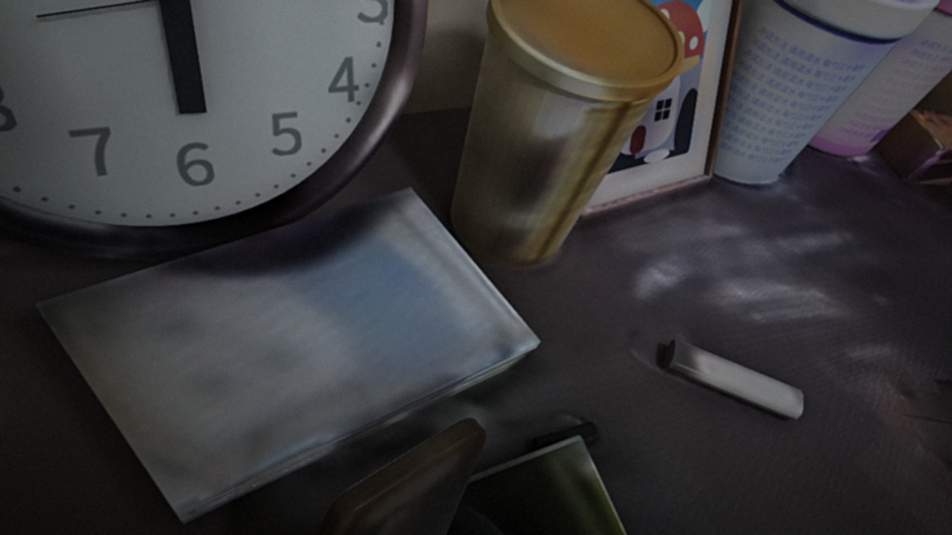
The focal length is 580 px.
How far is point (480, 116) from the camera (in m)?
0.33
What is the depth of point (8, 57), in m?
0.26
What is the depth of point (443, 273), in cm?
34.7
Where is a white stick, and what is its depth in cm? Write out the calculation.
Location: (757, 387)
Opposite edges: (665, 351), (803, 408)
Apparent size = √((803 − 665)² + (408 − 351)²) = 149 px
True size ≈ 9.1 cm
Depth = focal length × true size ÷ apparent size = 580 × 9.1 ÷ 149 = 35.4 cm
